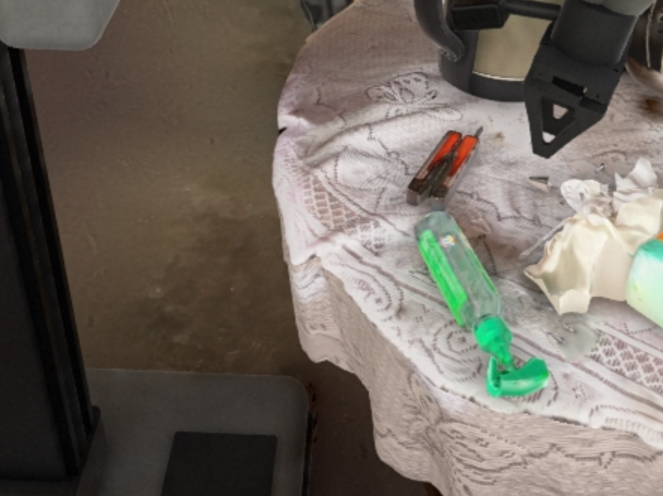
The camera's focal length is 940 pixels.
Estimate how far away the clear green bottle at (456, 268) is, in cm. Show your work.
Actual span ≈ 3.5 cm
Edge pixels: (436, 281), (476, 258)
Apparent span = √((476 - 436)² + (281 - 258)²) = 46 px
Distance from the camera = focal length · actual span / apparent span = 940 · 3.5 / 46 = 71.5 cm
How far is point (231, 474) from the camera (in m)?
1.30
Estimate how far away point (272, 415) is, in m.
1.40
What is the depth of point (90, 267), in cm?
193.8
